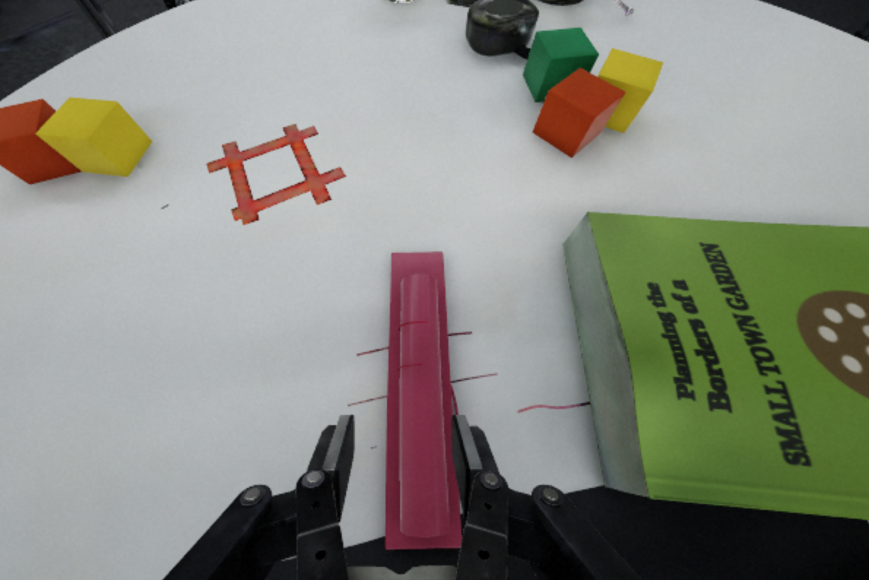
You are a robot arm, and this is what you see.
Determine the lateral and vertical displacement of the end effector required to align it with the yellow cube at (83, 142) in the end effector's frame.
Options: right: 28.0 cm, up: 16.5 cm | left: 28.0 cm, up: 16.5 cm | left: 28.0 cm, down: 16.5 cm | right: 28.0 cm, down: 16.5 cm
left: 28.0 cm, up: 16.5 cm
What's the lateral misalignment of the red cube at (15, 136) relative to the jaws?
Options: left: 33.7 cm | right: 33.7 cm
left: 33.7 cm
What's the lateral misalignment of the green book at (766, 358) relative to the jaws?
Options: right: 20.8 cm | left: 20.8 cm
right: 20.8 cm
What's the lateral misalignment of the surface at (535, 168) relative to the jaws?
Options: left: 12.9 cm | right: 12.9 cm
right: 12.9 cm
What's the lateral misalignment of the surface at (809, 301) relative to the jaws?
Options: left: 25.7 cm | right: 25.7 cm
right: 25.7 cm
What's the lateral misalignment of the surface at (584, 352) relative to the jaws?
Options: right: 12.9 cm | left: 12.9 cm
right: 12.9 cm
